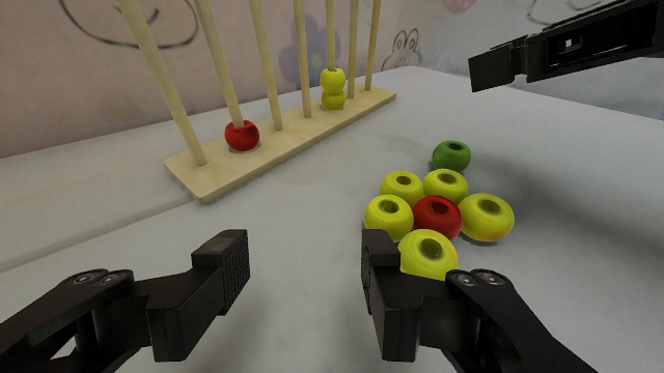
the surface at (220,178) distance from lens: 16.1 cm.
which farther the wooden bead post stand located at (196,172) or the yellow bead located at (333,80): The yellow bead.
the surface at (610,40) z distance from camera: 8.6 cm.
